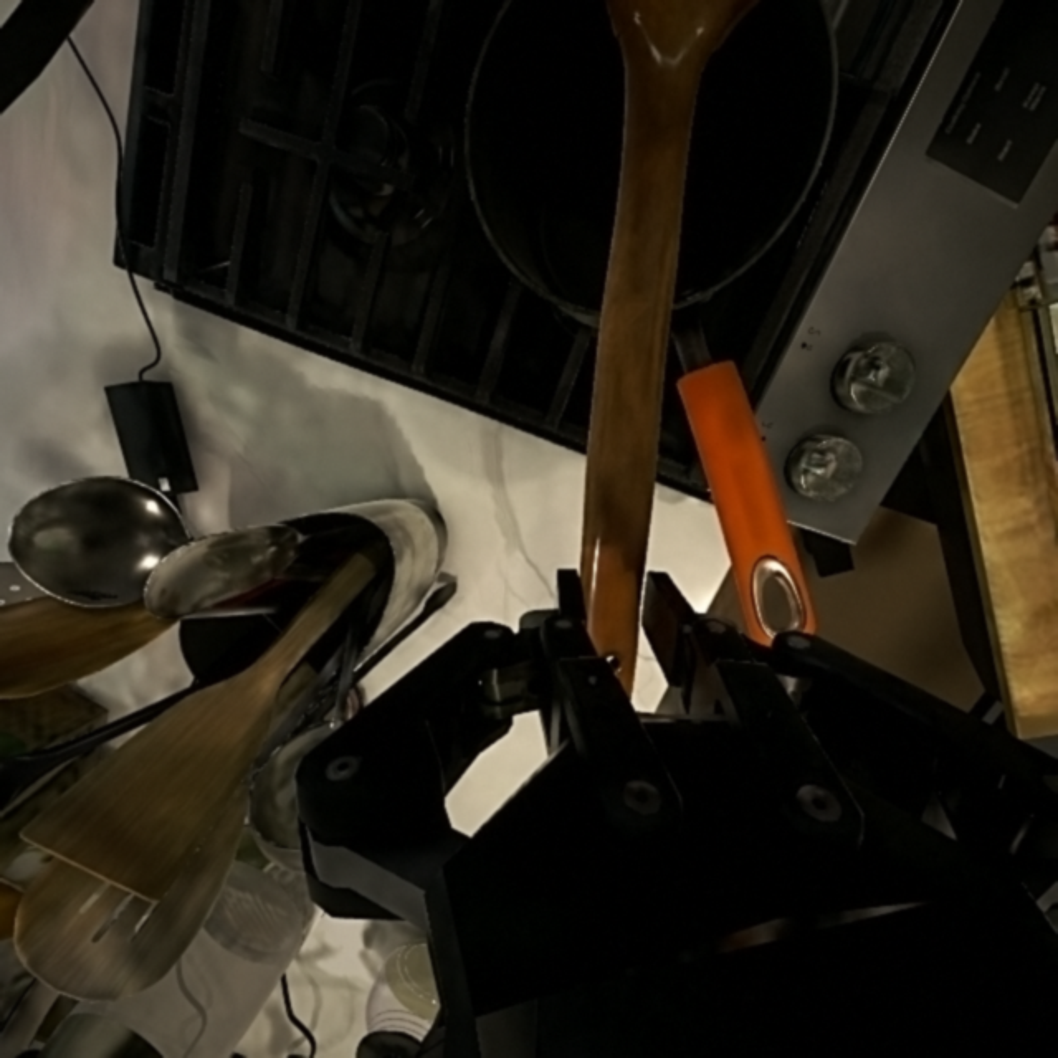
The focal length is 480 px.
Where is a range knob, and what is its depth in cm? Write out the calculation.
Pixel: (815, 478)
Endpoints: (790, 456), (857, 478)
Span in the image = sqrt((857 - 790)**2 + (478 - 456)**2) = 71 px
Physical span ~ 5.1 cm
Depth = focal length * physical span / span in the image = 480 * 5.1 / 71 = 34.5 cm
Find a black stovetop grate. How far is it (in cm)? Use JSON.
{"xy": [182, 235], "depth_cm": 40.2}
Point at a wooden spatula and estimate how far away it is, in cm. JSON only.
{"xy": [154, 779], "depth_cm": 22.1}
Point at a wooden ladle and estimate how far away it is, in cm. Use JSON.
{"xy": [622, 433], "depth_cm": 14.1}
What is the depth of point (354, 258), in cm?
42.9
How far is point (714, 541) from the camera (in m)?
0.40
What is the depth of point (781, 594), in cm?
128.8
